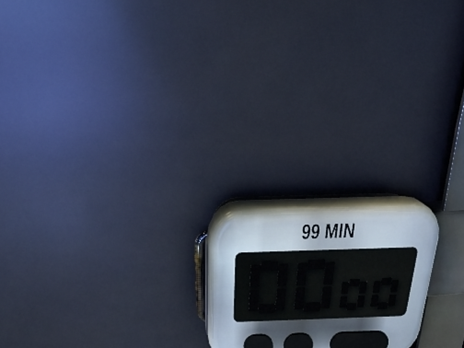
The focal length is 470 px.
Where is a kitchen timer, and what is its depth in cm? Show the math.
Location: (351, 291)
Endpoints: (196, 281), (430, 274)
Apparent size = √((430 - 196)² + (281 - 274)²) = 234 px
Physical size ≈ 8.4 cm
Depth = focal length · physical size / apparent size = 470 · 8.4 / 234 = 16.9 cm
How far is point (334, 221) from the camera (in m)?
0.157
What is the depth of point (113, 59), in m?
0.153
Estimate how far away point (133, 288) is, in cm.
18.8
